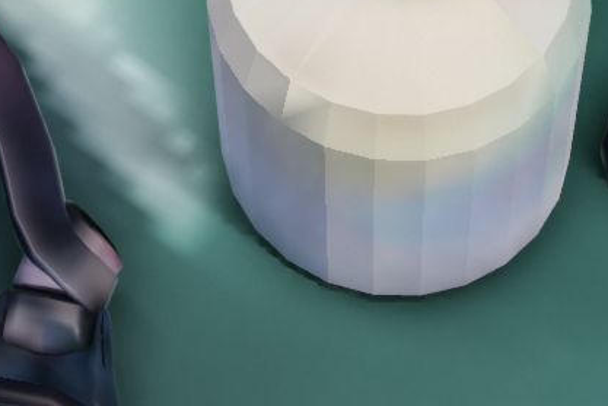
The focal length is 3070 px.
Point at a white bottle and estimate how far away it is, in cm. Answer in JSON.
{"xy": [403, 151], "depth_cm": 47.2}
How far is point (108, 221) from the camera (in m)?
0.537
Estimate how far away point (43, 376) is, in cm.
50.5
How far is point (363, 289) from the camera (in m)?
0.525
